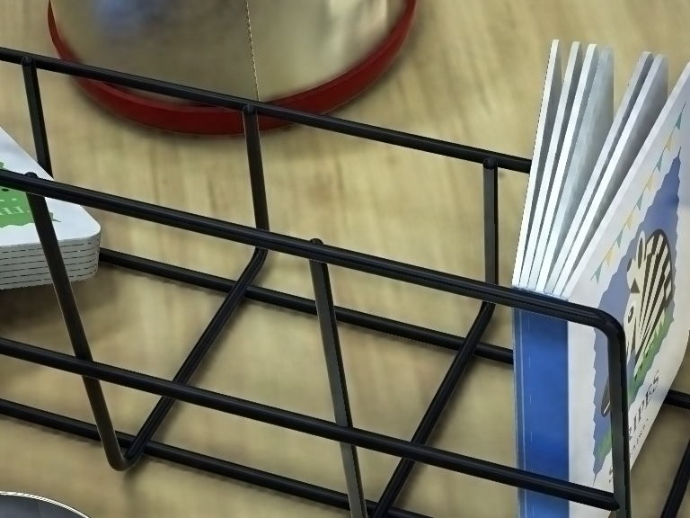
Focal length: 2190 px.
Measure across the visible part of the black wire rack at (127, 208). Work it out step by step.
Real size ≈ 9.8 cm
Opposite edges: (272, 489), (349, 120)
Size in pixels = √((349 − 272)² + (489 − 120)²) = 377 px
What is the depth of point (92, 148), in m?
0.652
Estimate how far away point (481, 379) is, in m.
0.574
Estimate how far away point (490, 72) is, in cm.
66.6
